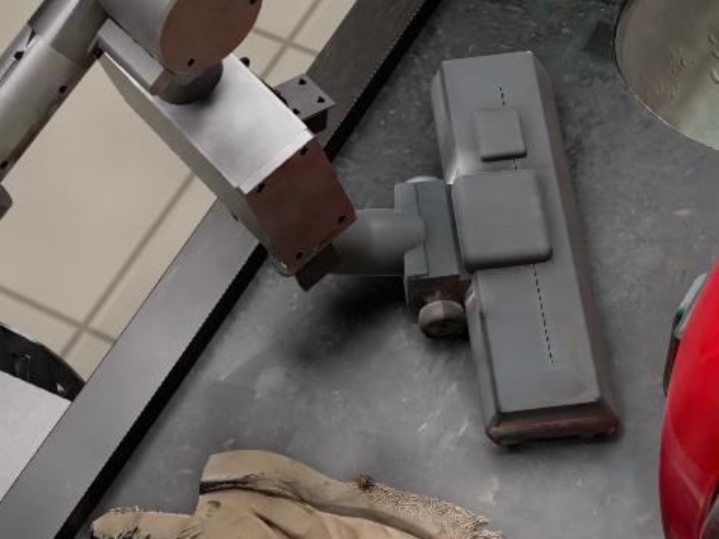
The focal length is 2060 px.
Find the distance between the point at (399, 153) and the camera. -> 1.29 meters
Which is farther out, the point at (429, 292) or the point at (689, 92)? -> the point at (689, 92)
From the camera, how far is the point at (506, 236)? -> 1.19 meters
